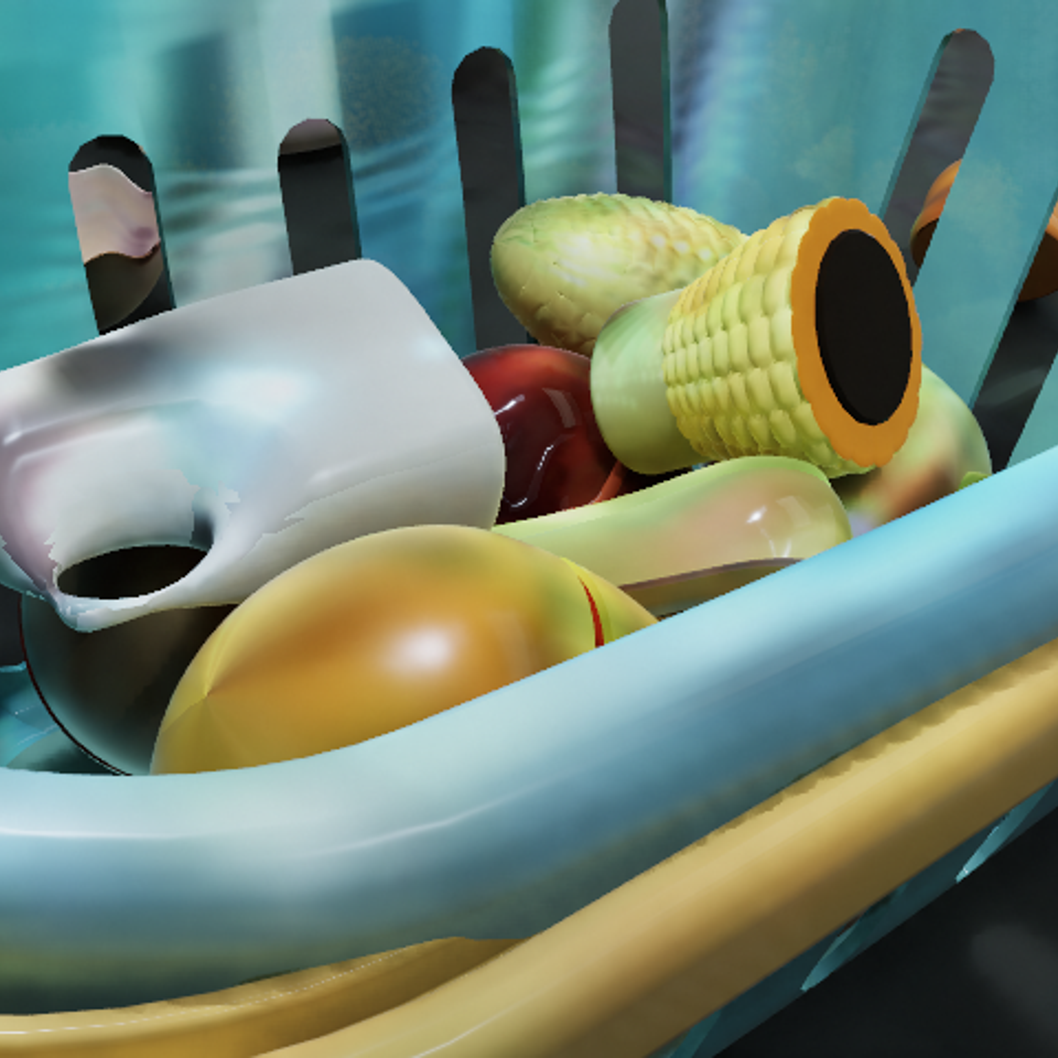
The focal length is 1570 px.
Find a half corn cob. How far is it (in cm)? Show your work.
Pixel: (836, 298)
Edge pixels: (597, 337), (921, 337)
Span in the image = 921 - 597 = 324 px
Actual span: about 5.0 cm
Depth = focal length * actual span / span in the image = 1570 * 5.0 / 324 = 24.2 cm
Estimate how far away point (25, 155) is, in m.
0.22
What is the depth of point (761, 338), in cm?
21.6
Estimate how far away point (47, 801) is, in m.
0.08
